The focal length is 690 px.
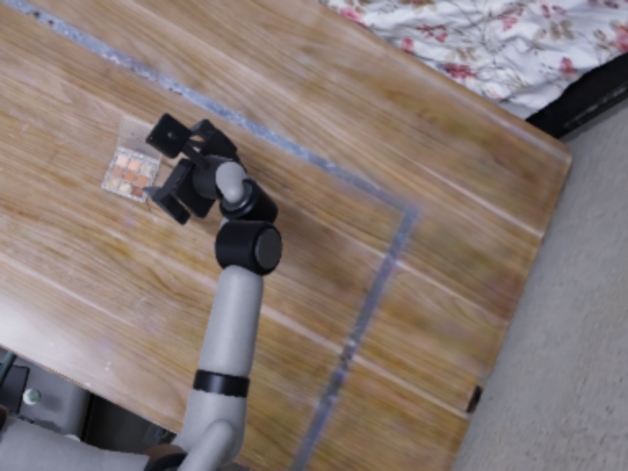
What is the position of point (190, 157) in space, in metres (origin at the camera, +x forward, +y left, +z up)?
(0.878, 0.156, 0.098)

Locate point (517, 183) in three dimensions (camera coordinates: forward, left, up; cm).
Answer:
(121.5, -36.2, 9.2)

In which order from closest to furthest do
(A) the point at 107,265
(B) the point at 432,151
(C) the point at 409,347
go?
(A) the point at 107,265 → (C) the point at 409,347 → (B) the point at 432,151

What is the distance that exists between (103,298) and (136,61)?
383 millimetres

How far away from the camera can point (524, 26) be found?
1.065 metres

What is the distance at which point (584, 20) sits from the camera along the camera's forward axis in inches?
39.10

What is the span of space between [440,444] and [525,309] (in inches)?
10.22

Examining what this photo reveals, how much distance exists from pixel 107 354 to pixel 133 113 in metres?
0.374

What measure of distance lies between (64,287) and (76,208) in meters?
0.119

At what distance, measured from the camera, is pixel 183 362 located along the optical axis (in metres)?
1.035

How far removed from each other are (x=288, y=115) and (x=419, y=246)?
1.014 feet

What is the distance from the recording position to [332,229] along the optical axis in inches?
44.32

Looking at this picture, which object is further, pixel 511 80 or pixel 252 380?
pixel 511 80

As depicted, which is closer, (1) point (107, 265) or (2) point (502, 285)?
(1) point (107, 265)

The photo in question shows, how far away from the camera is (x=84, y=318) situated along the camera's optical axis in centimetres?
101.8

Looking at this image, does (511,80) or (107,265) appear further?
(511,80)

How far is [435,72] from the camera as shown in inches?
48.28

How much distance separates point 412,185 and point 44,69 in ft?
2.024

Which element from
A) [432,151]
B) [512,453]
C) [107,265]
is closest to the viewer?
[512,453]

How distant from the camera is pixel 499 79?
121.0cm

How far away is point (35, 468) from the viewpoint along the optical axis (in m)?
0.675

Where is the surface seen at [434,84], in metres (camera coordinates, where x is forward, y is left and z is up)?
(1.221, -0.214, 0.269)

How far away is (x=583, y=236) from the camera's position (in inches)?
42.48
